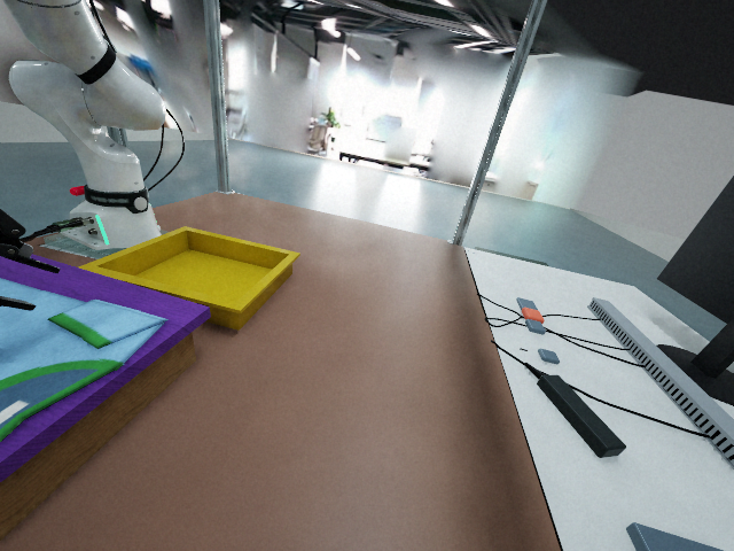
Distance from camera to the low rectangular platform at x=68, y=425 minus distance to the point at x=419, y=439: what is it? -5.8 inches
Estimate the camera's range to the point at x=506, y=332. 29.0 inches
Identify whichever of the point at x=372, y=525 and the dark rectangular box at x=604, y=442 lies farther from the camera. the dark rectangular box at x=604, y=442
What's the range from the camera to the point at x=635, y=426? 21.0 inches
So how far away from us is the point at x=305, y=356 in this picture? 21.1 inches
